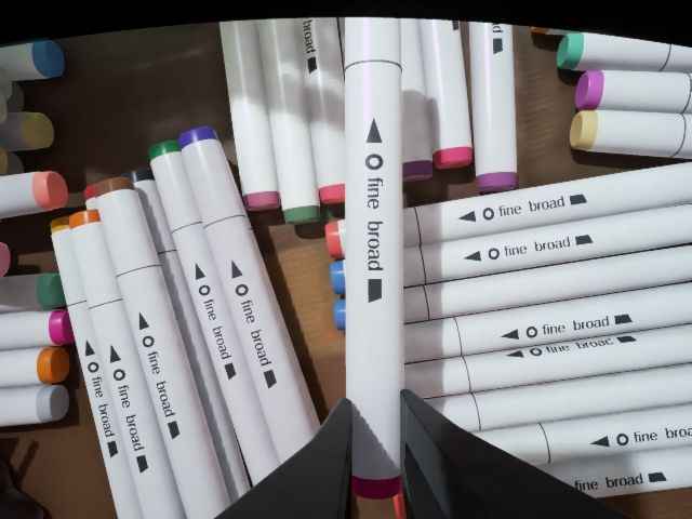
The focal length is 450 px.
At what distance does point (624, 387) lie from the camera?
16.5 centimetres

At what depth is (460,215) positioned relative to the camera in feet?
0.560

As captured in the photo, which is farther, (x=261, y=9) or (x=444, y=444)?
(x=444, y=444)

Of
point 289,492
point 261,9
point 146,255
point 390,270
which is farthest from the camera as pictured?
point 146,255

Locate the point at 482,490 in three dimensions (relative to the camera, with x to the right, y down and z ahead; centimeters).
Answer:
(1.8, 3.1, 6.0)

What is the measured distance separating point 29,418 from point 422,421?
0.175 m

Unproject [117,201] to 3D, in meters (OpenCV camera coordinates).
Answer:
(-0.086, -0.022, 0.167)

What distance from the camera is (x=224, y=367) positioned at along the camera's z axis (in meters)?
0.176

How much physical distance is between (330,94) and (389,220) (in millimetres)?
82

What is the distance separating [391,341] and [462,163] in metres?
0.094

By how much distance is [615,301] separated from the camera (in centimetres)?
16.7

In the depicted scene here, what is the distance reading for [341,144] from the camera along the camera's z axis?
6.91 inches

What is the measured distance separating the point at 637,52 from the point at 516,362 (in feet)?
0.411

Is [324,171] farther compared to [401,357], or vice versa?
[324,171]

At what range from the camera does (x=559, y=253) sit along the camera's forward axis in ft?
0.552

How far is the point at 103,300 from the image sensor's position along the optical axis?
6.53 inches

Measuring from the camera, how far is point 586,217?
17.0 centimetres
